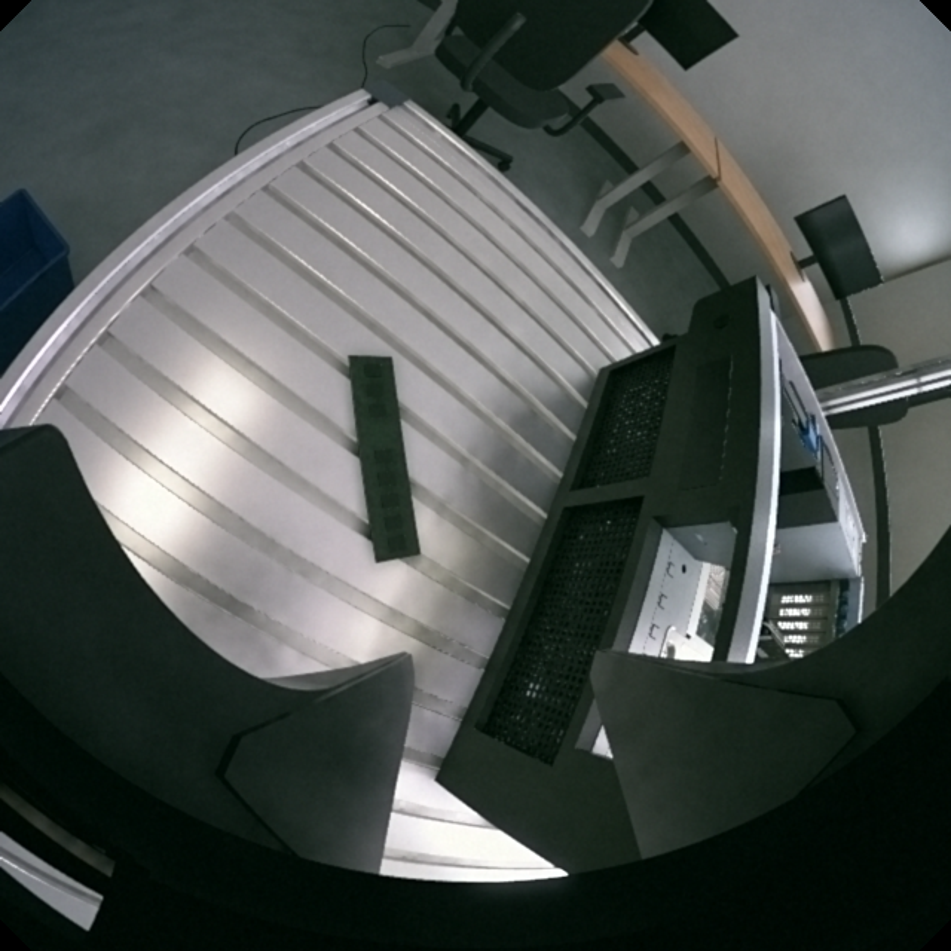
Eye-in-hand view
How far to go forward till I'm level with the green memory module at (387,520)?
15.0cm
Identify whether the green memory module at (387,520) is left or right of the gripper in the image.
left
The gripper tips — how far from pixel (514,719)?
17.0cm
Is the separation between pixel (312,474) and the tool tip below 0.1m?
no
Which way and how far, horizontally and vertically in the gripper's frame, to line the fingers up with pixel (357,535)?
8.0cm left / 4.7cm down
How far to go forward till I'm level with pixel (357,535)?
13.9cm
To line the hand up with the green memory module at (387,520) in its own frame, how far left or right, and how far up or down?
6.3cm left / 4.3cm down
